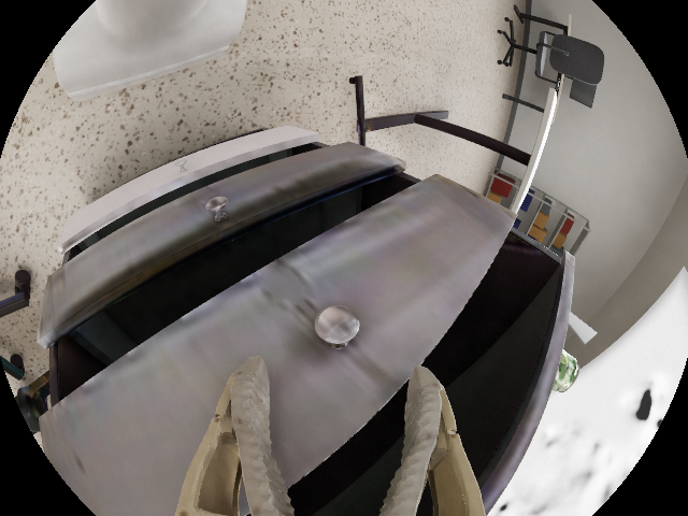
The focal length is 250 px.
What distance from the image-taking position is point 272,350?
0.149 m

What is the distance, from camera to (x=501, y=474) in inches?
3.42

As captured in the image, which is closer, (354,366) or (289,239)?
(354,366)

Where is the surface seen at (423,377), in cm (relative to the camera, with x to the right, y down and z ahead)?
(3.6, 5.5, 10.0)

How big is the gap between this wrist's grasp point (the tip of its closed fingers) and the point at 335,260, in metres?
0.106

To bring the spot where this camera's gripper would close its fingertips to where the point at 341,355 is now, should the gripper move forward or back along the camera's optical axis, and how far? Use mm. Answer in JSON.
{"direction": "forward", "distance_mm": 27}

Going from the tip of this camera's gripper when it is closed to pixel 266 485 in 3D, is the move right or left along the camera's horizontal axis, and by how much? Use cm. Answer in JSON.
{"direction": "left", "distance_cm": 2.1}

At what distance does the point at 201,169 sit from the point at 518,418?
1.770ft

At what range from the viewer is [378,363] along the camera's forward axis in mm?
145

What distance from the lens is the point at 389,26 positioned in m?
0.746

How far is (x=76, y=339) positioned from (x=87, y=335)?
0.061 feet

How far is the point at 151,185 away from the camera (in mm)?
346

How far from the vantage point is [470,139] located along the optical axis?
1003 mm

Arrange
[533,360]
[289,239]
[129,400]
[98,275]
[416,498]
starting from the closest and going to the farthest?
[416,498] → [129,400] → [533,360] → [98,275] → [289,239]

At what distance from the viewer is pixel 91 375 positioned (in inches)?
6.85

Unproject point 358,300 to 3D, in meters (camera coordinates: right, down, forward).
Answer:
(0.011, 0.032, 0.181)

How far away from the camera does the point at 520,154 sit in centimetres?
85.0

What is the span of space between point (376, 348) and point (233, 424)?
0.102 meters

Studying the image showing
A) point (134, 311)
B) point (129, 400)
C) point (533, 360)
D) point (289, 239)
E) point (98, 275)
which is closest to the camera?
point (129, 400)

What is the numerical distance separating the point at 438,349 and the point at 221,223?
0.522m

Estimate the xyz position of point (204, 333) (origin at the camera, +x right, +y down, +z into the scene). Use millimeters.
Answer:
(-101, 55, 154)

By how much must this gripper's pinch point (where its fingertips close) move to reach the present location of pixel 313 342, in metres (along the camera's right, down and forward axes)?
(-0.017, -0.004, 0.033)

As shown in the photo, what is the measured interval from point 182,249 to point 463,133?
1.252m

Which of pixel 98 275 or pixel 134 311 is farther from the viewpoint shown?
pixel 134 311

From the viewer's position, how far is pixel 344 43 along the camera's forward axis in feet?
2.262

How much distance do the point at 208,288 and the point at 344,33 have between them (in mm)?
972
